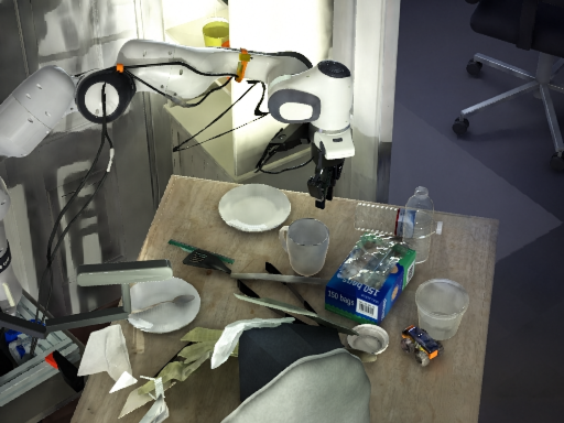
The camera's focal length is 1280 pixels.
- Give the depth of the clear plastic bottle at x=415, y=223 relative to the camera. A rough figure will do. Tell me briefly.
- Approximately 9 feet.
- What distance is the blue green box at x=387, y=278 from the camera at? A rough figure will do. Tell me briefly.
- Somewhere near 9 feet.
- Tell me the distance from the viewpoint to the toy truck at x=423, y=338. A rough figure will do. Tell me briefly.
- Roughly 9 feet.
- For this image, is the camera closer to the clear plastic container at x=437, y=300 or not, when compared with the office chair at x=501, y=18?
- yep
